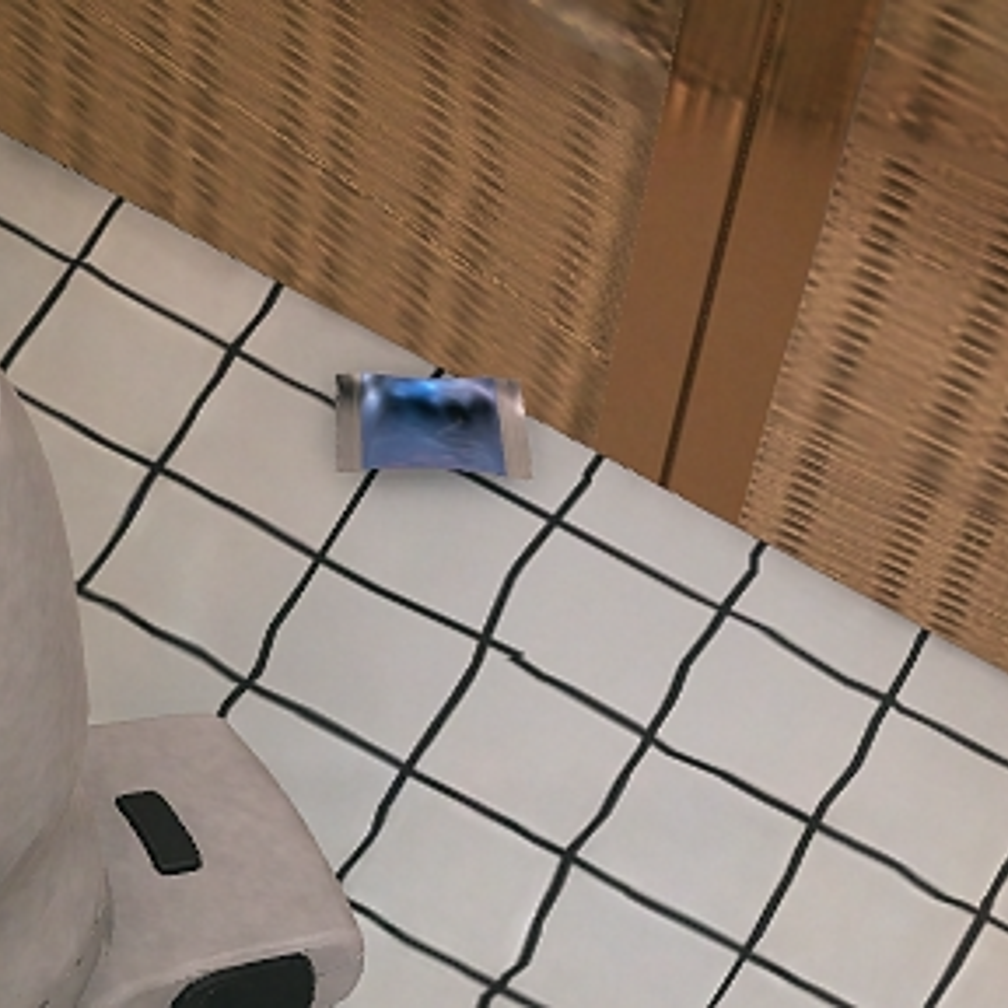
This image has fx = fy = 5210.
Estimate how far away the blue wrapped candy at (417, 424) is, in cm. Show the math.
Physical size ~ 4.8 cm
Edges: (336, 421), (524, 428)
Apparent size = sqrt((524 - 336)**2 + (428 - 421)**2) = 188 px
Distance = focal length * physical size / apparent size = 5210 * 4.8 / 188 = 133.0 cm
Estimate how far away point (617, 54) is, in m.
1.684
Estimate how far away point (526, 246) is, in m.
1.849
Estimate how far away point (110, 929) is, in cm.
93.6
